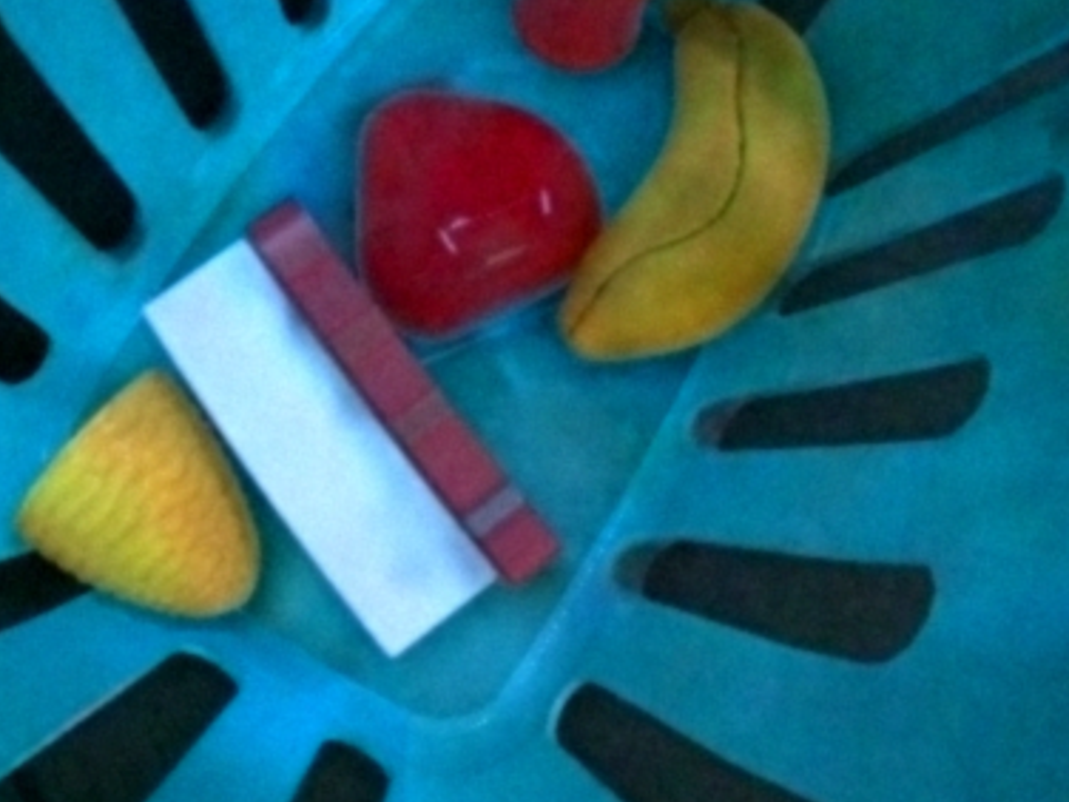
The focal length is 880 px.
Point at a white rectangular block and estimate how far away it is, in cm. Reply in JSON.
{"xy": [368, 513], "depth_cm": 13.0}
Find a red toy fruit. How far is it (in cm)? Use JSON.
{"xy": [439, 223], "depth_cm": 15.8}
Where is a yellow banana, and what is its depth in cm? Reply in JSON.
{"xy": [646, 294], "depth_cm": 15.5}
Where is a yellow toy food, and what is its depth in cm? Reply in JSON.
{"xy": [146, 513], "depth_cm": 12.4}
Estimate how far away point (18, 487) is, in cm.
14.4
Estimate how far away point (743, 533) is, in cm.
13.8
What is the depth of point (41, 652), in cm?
10.4
